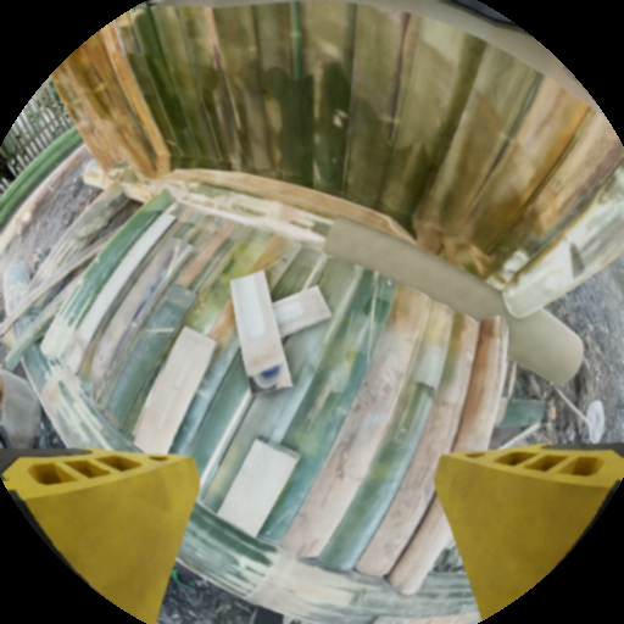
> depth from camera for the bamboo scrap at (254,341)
0.272m
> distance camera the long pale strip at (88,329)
0.272m
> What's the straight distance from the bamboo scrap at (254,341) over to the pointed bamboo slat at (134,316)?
0.189m
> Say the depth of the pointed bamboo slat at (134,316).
0.283m
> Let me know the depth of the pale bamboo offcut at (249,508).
0.199m
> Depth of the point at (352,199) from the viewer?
0.299m
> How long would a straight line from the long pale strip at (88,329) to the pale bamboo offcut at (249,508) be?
0.352m
